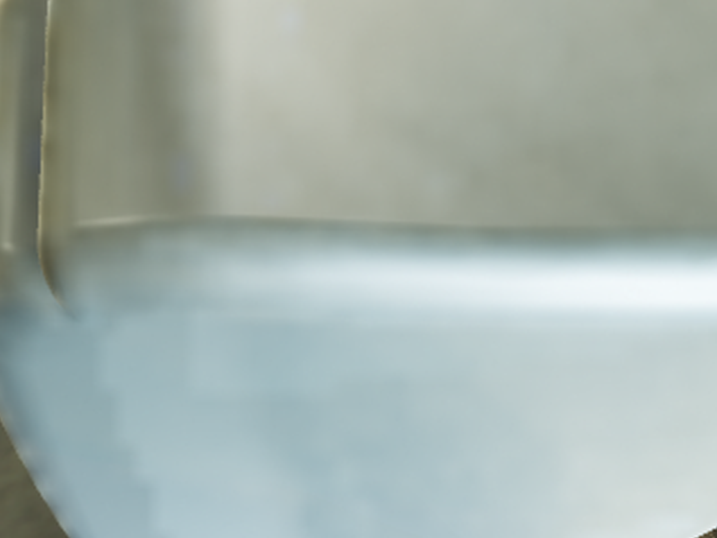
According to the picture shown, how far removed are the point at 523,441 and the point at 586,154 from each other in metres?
0.025

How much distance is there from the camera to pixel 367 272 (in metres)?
0.079

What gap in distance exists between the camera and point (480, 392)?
92mm

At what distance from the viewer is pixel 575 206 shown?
0.261 ft

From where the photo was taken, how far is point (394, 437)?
100 mm

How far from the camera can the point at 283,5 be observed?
8.0 centimetres

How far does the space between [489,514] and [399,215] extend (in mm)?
47

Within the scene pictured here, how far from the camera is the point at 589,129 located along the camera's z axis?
0.080 m

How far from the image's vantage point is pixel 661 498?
4.66 inches

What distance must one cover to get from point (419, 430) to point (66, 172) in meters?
0.027

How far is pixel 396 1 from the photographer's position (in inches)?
3.19

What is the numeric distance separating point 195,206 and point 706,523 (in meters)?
0.065

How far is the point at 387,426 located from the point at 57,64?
28mm

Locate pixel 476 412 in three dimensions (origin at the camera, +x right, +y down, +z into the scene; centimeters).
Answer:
(0.6, 0.7, 9.5)

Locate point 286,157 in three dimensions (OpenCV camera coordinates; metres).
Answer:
(-0.003, -0.005, 0.079)

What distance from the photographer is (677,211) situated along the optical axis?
8.0 centimetres

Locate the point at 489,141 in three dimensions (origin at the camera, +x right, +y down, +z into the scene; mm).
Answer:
(6, -6, 80)
